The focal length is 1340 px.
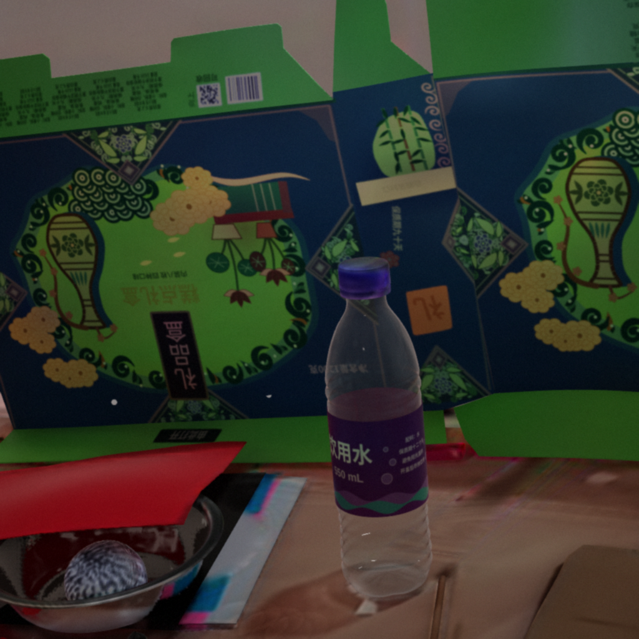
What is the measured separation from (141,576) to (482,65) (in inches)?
17.46

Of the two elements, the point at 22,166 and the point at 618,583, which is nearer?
the point at 618,583

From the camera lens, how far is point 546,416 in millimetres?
1081

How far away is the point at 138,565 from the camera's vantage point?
2.894ft

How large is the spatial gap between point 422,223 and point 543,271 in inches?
4.03

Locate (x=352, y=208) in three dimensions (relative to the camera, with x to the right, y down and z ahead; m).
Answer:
(0.026, -0.088, 1.057)

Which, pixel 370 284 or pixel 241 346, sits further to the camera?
pixel 241 346

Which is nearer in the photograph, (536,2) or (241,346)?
(536,2)

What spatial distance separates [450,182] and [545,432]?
8.44 inches

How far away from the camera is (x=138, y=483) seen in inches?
38.87

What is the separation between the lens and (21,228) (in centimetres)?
114.7

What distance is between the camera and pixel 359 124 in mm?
1024

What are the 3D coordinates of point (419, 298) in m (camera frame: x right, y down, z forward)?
(0.082, -0.017, 1.087)

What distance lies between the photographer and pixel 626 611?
2.721 ft

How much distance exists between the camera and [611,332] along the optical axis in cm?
105.7

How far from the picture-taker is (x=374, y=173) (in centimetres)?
104.2

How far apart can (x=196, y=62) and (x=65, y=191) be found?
0.541ft
